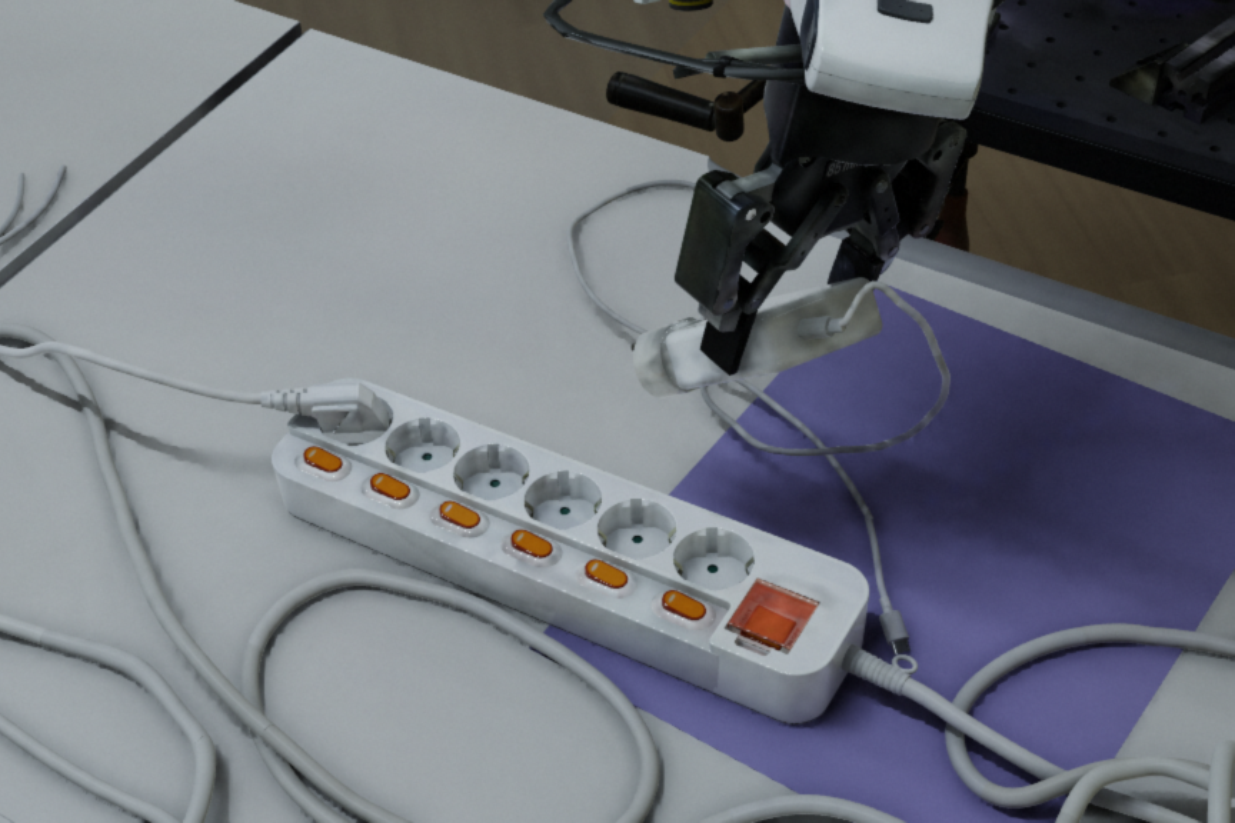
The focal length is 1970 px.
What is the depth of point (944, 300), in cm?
112.5
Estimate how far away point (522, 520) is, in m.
0.97
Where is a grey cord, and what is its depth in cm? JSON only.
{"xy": [57, 185], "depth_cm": 126.1}
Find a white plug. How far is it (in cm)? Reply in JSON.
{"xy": [359, 419], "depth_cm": 102.1}
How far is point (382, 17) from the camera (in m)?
2.69
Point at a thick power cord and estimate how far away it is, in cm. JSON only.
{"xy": [266, 730], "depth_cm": 91.8}
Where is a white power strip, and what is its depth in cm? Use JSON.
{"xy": [428, 476], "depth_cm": 99.8}
